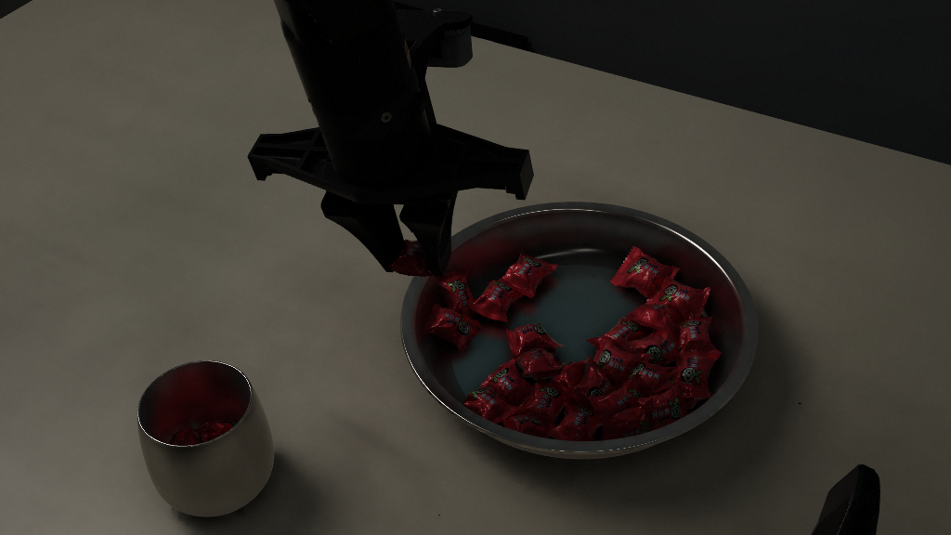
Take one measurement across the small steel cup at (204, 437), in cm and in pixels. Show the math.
Actual span ≈ 9.1 cm
Edges: (180, 365), (229, 512)
Apparent span = √((229 − 180)² + (512 − 365)²) = 155 px
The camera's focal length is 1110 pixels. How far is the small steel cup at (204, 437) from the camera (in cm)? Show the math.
Depth = focal length × actual span / apparent span = 1110 × 9.1 / 155 = 65.2 cm
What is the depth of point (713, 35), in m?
1.27
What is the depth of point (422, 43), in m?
0.60
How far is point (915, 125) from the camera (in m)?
1.21
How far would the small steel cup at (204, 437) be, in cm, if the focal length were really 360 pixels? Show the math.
Depth = focal length × actual span / apparent span = 360 × 9.1 / 155 = 21.1 cm
